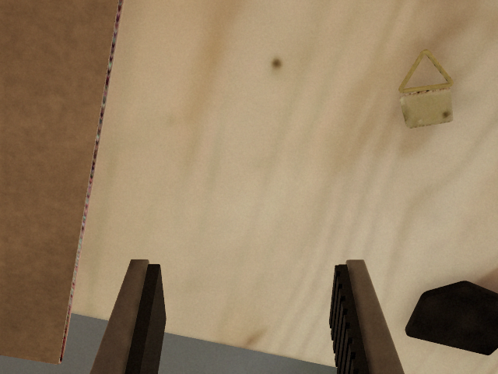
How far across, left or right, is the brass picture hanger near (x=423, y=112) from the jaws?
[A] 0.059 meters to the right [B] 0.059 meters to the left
[A]
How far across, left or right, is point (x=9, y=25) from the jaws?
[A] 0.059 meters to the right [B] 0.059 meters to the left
[B]
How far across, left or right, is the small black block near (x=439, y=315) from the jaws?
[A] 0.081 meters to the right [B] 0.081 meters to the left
[A]
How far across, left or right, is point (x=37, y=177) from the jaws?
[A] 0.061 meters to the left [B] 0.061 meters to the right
[A]
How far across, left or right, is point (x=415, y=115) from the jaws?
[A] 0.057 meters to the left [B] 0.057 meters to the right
[B]
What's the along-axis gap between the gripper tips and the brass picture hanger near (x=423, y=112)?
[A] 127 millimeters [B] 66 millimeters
[B]
